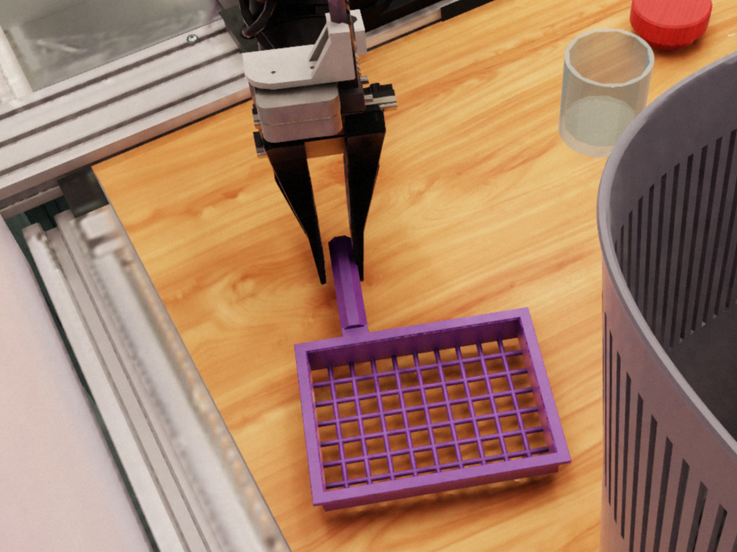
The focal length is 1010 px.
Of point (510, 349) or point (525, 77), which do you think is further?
point (525, 77)

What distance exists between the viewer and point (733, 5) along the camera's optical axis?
80.3 centimetres

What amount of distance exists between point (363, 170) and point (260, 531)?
0.705 feet

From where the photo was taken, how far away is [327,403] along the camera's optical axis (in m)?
0.60

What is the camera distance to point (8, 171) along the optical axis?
0.76 m

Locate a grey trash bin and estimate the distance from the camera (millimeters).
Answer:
(726, 350), 427 millimeters

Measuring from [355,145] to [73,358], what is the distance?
2.767 ft

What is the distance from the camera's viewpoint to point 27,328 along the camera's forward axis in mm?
547

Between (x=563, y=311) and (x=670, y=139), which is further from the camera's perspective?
(x=563, y=311)

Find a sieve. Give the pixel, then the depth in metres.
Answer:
(502,324), 0.604 metres

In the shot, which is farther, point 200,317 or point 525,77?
point 525,77

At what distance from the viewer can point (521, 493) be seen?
0.56 meters

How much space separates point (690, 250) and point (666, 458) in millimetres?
110

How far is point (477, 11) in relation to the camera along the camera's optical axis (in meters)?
0.83

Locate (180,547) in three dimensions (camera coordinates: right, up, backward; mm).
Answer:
(-111, -161, -600)

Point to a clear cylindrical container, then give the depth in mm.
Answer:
[597,92], 668 mm

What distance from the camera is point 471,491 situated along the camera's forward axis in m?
0.56

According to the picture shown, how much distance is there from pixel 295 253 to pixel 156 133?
6.51 inches

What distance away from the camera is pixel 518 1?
829 millimetres

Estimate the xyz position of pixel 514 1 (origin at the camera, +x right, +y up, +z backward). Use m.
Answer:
(0.119, 0.224, -0.829)

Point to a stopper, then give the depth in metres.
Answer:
(668, 9), 0.763 metres
